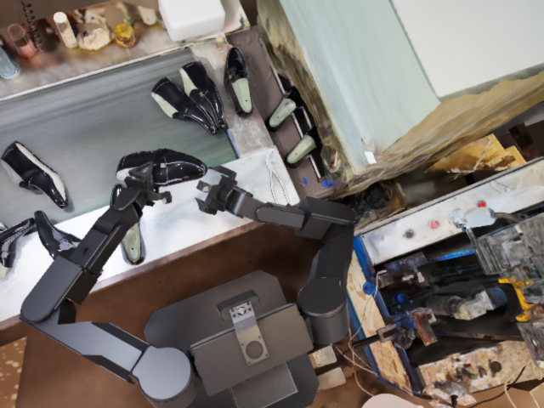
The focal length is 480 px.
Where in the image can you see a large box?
[354,81]

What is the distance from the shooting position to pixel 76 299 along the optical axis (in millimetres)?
1198

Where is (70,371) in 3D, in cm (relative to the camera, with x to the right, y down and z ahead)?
(-88.7, 73.8, 209.0)

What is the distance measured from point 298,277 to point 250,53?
3.606 ft

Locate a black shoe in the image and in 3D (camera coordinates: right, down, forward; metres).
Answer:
(235, 74), at (-0.129, -0.454, 1.664)

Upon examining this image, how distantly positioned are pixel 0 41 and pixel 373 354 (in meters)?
1.88

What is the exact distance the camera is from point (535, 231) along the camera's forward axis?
1.23 m

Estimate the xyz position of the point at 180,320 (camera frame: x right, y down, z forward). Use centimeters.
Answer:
(-38.0, 48.6, 197.8)

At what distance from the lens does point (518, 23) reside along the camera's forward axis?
1026mm

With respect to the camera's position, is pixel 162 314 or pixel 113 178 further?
pixel 162 314

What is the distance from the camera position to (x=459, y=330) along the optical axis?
5.781ft

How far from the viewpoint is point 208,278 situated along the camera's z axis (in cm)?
228.1

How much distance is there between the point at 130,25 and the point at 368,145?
102.4 cm

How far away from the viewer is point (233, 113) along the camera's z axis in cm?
170.6

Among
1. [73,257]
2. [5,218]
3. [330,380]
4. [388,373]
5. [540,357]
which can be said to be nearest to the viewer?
[73,257]

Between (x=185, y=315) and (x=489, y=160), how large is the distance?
130.1cm

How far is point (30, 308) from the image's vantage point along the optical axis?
1.14 meters

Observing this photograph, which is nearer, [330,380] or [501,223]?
[501,223]

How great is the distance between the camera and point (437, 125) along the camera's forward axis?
3.676 ft
